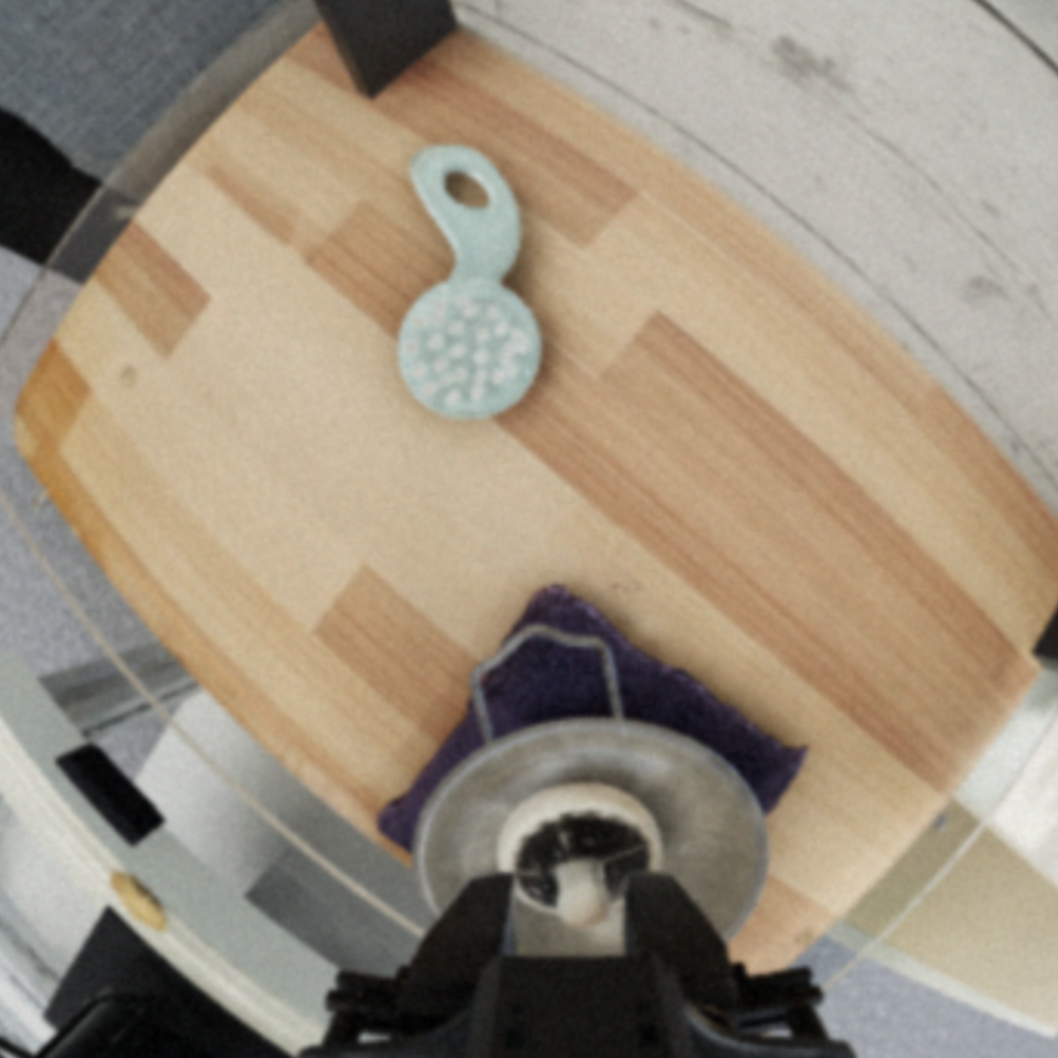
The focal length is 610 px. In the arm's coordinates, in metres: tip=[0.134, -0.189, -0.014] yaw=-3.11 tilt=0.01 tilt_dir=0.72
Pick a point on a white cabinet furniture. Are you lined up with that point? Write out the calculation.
White cabinet furniture: at (920, 976)
Spot straight below the gripper: (571, 877)
Gap right in the image ≈ 0.224 m
Gap up in the image ≈ -0.200 m
Image right, in the arm's axes = (cos(yaw), sin(yaw)) = (cos(-3.11), sin(-3.11)) = (-1.000, -0.032)
Image up, in the arm's axes = (-sin(yaw), cos(yaw)) = (0.032, -1.000)
Move = gap right × image right + gap up × image up = 0.224 × (-1.000, -0.032) + (-0.200) × (0.032, -1.000) = (-0.230, 0.193) m
Goal = tip + move = (0.134, -0.189) + (-0.230, 0.193) = (-0.096, 0.004) m
Distance to move = √((-0.230)² + 0.193²) = 0.300 m
Lined up (within 0.02 m)? 0.300 ≥ 0.02, so no
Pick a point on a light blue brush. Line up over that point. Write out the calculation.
Light blue brush: at (453, 363)
Spot straight below the gripper: (571, 877)
Gap right in the image ≈ -0.035 m
Gap up in the image ≈ 0.147 m
Image right, in the arm's axes = (cos(yaw), sin(yaw)) = (cos(-3.11), sin(-3.11)) = (-1.000, -0.032)
Image up, in the arm's axes = (-sin(yaw), cos(yaw)) = (0.032, -1.000)
Move = gap right × image right + gap up × image up = -0.035 × (-1.000, -0.032) + 0.147 × (0.032, -1.000) = (0.040, -0.146) m
Goal = tip + move = (0.134, -0.189) + (0.040, -0.146) = (0.174, -0.335) m
Distance to move = √(0.040² + (-0.146)²) = 0.151 m
Lined up to begin with (within 0.02 m)? 0.151 ≥ 0.02, so no
